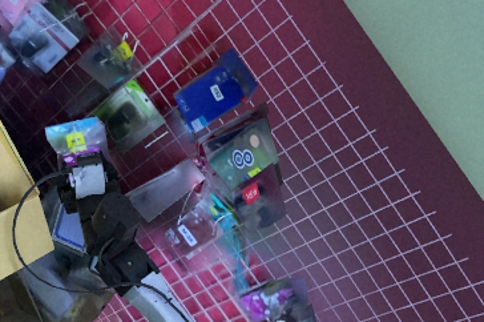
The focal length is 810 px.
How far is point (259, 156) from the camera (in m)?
1.56
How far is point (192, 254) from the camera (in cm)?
182.8
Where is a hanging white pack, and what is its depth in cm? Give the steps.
Pixel: (37, 47)
Edge pixels: (23, 16), (63, 56)
Size in pixels = √((63 - 23)² + (56 - 16)²) = 57 px
True size ≈ 12.2 cm
Depth = focal length × true size / size in pixels = 810 × 12.2 / 57 = 173.4 cm
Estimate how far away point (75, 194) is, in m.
1.47
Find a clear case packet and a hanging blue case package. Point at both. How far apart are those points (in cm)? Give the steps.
Clear case packet: pixel (201, 236), depth ≈ 178.5 cm
Hanging blue case package: pixel (224, 76), depth ≈ 152.6 cm
Gap in the image plane ≈ 31.2 cm
Depth gap = 178.5 - 152.6 = 25.9 cm
Straight-line distance = √(gap in the image plane² + depth gap²) = √(31.2² + 25.9²) = 40.5 cm
